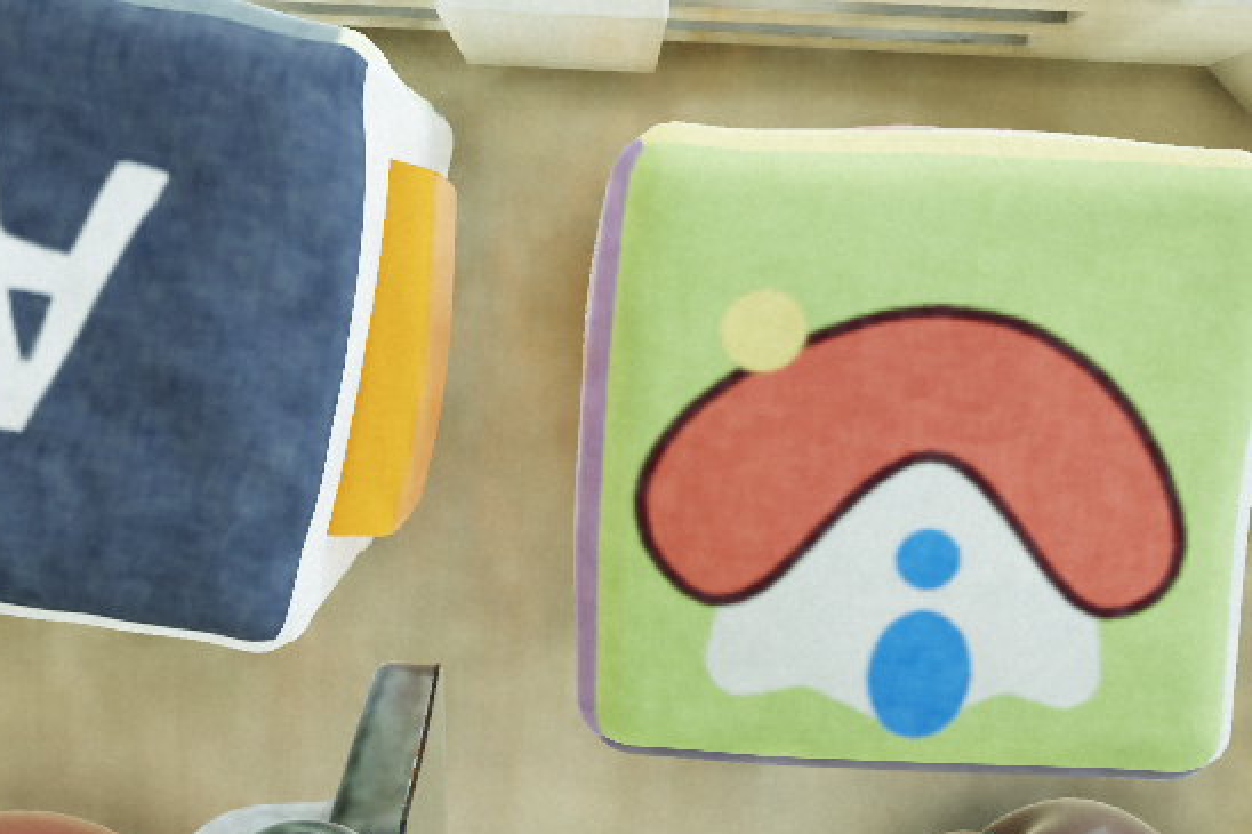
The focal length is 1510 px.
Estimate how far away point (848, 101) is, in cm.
24.8
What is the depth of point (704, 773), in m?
0.268
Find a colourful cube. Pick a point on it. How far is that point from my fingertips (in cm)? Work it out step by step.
Where the fingertips would meet: at (837, 707), depth ≈ 17.0 cm
Colourful cube: at (805, 467), depth ≈ 17.6 cm
Ahead = object depth − fingertip depth = 17.6 − 17.0 = 0.6 cm
Right of the fingertips ≈ -0.3 cm
Down from the fingertips ≈ -2.7 cm
Total distance = √(ahead² + right² + down²) = √(0.6² + (-0.3)² + (-2.7)²) = 2.8 cm
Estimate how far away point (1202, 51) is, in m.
0.231
